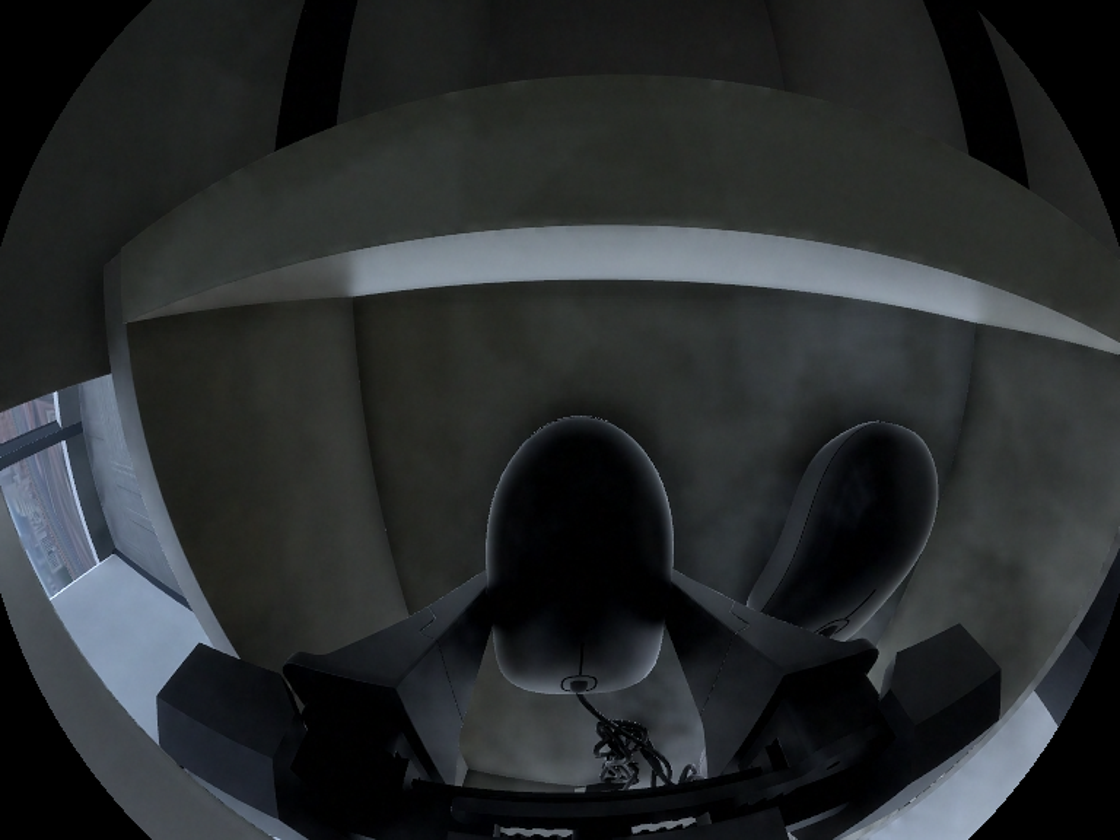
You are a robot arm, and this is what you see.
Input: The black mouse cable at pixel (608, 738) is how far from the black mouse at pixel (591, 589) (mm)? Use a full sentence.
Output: The black mouse at pixel (591, 589) and the black mouse cable at pixel (608, 738) are 125 mm apart.
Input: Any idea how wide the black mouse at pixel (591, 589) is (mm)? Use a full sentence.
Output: The span of the black mouse at pixel (591, 589) from edge to edge is 52 mm.
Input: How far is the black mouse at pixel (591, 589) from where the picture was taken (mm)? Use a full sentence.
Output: The distance between the camera and the black mouse at pixel (591, 589) comes out to 95 mm.
